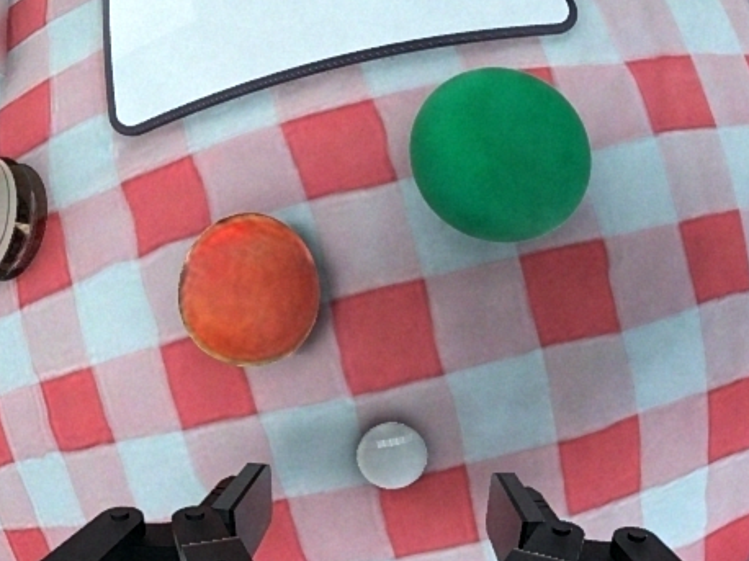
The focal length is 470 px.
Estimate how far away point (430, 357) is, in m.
0.187
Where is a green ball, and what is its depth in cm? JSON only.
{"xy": [533, 162], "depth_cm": 12.1}
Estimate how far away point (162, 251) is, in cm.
18.8
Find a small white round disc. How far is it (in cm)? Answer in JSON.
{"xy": [396, 457], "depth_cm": 18.5}
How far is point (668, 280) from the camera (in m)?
0.176
